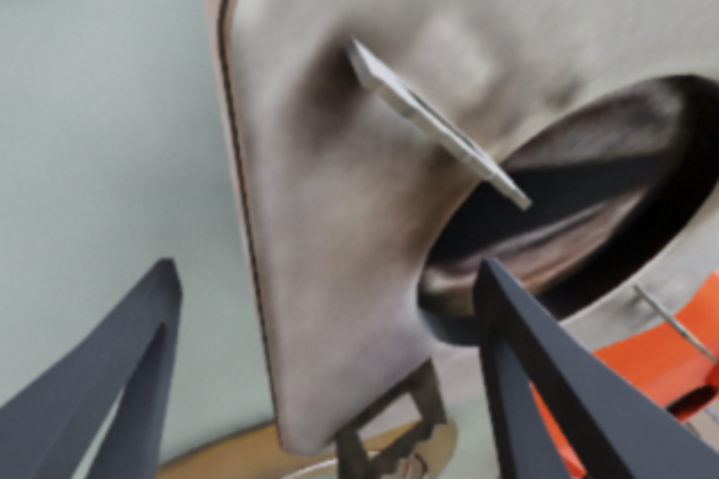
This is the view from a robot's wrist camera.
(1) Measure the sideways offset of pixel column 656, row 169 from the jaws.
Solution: Right 9.8 centimetres.
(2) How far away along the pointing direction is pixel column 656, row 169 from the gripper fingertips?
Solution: Approximately 3.7 centimetres.
